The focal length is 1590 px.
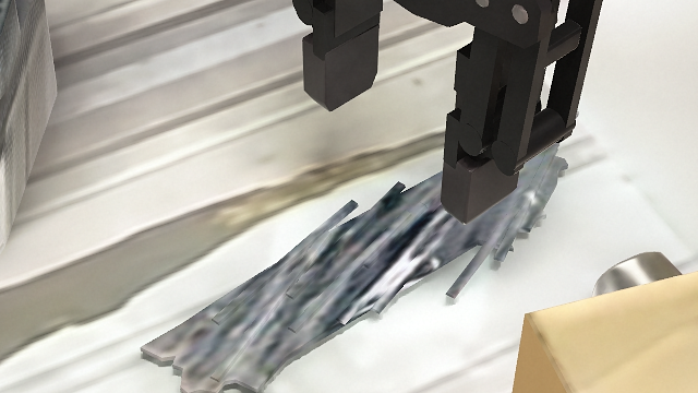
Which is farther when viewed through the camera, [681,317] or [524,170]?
[524,170]

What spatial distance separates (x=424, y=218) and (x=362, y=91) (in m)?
0.042

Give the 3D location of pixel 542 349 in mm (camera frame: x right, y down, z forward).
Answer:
(33, 26, 268)

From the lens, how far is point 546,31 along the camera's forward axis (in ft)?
0.993

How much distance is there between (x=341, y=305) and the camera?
1.292 feet

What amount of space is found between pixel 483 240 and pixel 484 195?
0.185ft

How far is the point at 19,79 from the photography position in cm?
41.3

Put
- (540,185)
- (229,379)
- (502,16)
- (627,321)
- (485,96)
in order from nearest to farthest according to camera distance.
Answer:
(627,321) < (502,16) < (485,96) < (229,379) < (540,185)

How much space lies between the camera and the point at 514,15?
303 mm

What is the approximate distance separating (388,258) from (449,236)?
0.018m

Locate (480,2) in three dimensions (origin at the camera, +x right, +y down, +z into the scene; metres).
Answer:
(0.026, -0.038, 0.309)

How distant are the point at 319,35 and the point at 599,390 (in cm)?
13.8

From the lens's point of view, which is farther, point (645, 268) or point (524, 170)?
point (524, 170)

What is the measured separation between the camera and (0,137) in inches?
15.77

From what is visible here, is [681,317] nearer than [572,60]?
Yes

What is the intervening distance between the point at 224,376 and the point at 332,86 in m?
0.074

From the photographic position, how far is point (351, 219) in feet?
1.346

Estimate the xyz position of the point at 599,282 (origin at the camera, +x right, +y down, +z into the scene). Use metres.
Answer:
(0.062, 0.021, 0.391)

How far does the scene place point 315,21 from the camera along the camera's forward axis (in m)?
0.368

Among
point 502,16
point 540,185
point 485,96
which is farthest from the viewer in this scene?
point 540,185

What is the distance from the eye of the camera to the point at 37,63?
1.413 feet

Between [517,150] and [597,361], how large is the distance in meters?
0.074

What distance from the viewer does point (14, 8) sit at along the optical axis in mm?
398
